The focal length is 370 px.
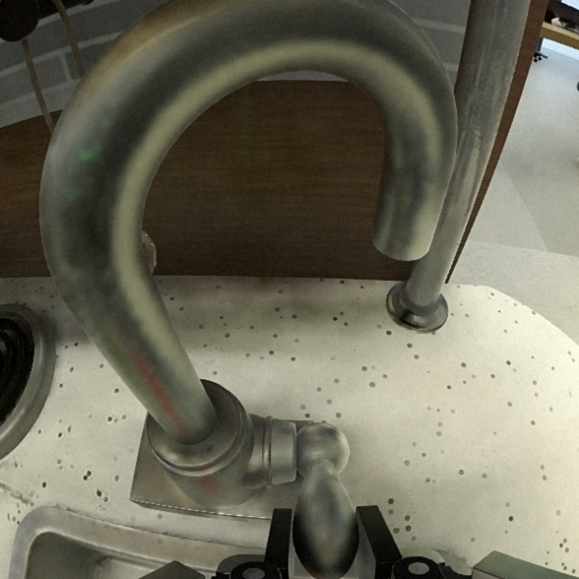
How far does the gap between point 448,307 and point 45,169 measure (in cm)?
24.7

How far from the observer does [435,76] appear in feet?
0.204

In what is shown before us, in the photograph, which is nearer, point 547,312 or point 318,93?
point 318,93

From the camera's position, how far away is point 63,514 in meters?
0.154

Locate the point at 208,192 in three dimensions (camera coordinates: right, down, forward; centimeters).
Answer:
(-4.8, -5.8, 21.4)

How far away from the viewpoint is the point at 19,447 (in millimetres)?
182

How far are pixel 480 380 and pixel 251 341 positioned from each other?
0.477ft

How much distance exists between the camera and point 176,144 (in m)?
0.189

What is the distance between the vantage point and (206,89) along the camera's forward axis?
0.046 meters

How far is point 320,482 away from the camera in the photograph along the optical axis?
114mm

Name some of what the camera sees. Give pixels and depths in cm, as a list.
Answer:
- tap spout [138,331]: 7.0 cm
- tap lever [315,507]: 10.0 cm

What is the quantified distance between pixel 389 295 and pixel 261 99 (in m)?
0.149

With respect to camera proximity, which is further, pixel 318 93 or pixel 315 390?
pixel 315 390

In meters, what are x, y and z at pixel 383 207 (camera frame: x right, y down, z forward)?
(0.025, -0.023, 0.099)

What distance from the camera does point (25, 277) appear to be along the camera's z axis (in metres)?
0.282

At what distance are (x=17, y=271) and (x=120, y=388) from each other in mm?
174

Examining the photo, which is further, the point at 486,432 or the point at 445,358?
the point at 445,358

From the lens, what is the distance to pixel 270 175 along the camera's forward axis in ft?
0.667
